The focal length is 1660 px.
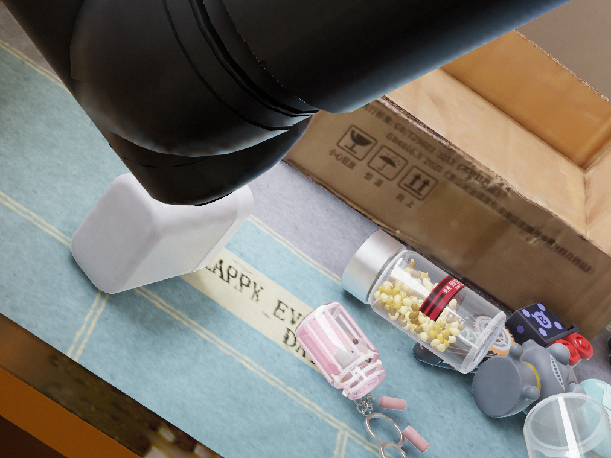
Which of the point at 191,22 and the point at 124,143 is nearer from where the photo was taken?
the point at 191,22

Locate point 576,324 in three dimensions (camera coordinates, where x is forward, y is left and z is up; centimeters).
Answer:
(109.3, -17.8, -6.3)

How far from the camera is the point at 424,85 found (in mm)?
1232

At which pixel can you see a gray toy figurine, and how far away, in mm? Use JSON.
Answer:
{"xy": [535, 365], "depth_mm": 995}

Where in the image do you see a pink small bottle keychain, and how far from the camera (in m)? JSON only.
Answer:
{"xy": [318, 330], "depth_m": 0.910}

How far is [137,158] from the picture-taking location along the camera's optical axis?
0.60 meters

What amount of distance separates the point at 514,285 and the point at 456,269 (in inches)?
1.54

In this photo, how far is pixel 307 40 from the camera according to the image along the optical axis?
0.49m

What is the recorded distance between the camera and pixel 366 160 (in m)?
1.05

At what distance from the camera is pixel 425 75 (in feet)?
4.09

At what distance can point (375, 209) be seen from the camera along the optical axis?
1.07 m

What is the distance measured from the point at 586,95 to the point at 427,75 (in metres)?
0.12

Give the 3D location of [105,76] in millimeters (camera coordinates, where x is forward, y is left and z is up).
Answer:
(543, 65, 50)

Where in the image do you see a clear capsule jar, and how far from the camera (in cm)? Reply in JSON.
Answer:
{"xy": [424, 297], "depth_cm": 95.9}

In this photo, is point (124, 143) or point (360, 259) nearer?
point (124, 143)

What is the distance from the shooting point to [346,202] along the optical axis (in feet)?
3.50

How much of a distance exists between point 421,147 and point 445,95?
21.3 centimetres

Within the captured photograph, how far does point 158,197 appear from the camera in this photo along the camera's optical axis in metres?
0.61

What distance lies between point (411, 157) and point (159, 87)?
529 mm
